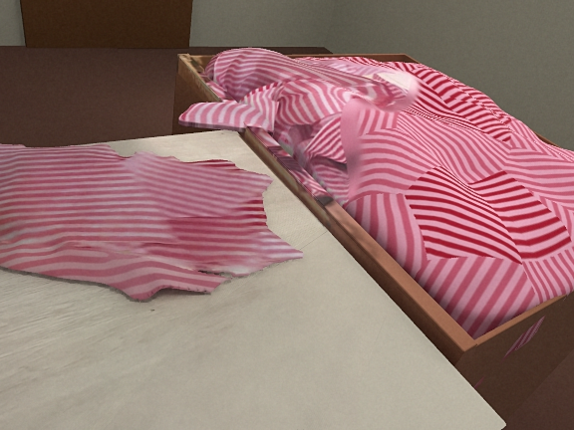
sensor-to-point at 315,77 distance (metres) = 0.817
the point at 563,156 distance from lens (metres) = 0.774
the point at 287,92-the point at 56,260 closer to camera = point at 56,260
the point at 474,156 camera range (metres) = 0.724
farthest of the point at 311,272 and the point at 289,396 = point at 311,272
d(the point at 563,156, the point at 287,92) (metres) = 0.472
the point at 311,272 to the point at 474,156 straight line (metres) = 0.356
spatial distance the point at 289,396 to the point at 315,77 (metres) = 0.569
